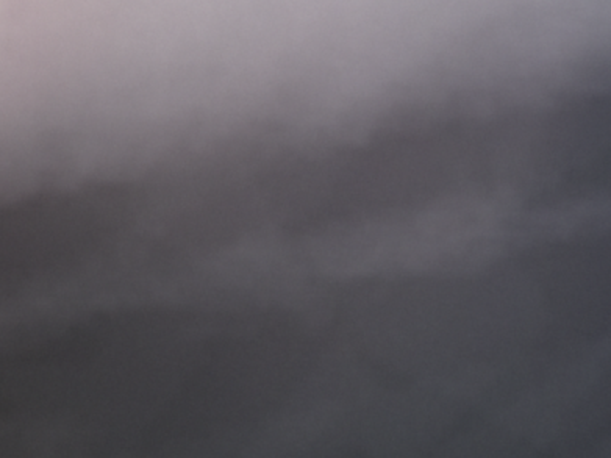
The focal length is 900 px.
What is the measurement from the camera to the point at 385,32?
0.256 ft

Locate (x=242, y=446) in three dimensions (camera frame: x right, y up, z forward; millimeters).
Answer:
(-5, -18, 74)

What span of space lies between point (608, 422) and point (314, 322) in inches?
1.00

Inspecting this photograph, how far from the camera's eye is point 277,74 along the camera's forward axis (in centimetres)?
7.8

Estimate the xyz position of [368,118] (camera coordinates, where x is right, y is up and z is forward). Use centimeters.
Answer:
(0.5, 1.0, 7.7)

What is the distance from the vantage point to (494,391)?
2.89 inches

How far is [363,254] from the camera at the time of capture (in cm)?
7.6

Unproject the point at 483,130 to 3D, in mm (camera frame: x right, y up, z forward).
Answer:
(15, 8, 76)

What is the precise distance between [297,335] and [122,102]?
25 mm

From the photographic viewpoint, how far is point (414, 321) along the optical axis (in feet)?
0.245

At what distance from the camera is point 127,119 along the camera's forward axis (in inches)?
3.10

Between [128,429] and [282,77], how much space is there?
0.105ft

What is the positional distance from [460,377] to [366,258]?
0.041ft

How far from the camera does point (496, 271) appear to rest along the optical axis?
0.075 m

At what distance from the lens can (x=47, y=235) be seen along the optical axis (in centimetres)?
7.8

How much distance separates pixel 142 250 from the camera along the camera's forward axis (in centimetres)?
7.7

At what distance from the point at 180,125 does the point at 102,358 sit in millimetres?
21
